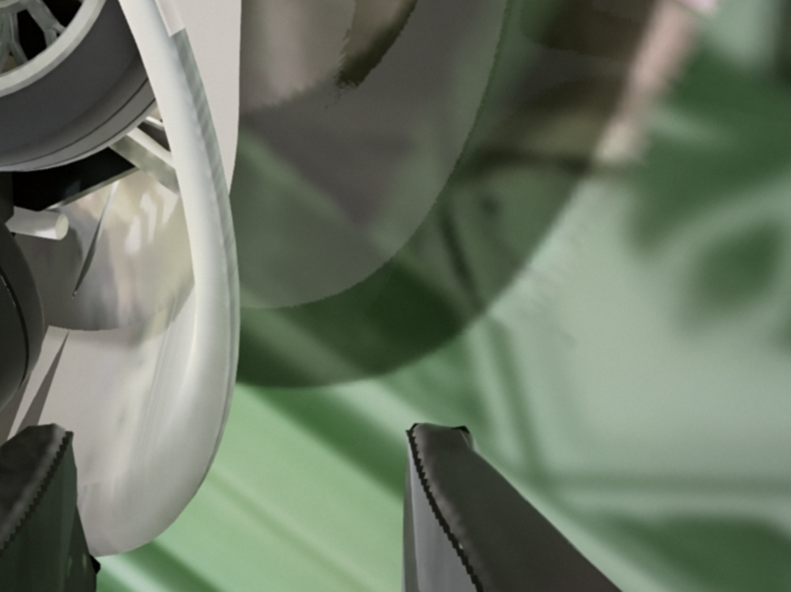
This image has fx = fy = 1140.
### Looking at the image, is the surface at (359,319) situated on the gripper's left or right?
From what I can see, right.

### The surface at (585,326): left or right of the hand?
Right for the surface at (585,326).

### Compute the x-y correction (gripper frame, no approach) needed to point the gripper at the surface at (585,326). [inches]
Move 1.7 in right and 0.7 in down.

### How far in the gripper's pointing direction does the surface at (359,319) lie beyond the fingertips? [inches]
Around 2.6 in forward.

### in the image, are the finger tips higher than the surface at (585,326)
No.

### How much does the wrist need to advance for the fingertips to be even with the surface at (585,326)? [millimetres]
About 51 mm.

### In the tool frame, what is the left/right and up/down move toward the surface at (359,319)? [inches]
Move the gripper 0.6 in right and 1.0 in down.

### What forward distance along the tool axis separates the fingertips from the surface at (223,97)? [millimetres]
The surface at (223,97): 44 mm.

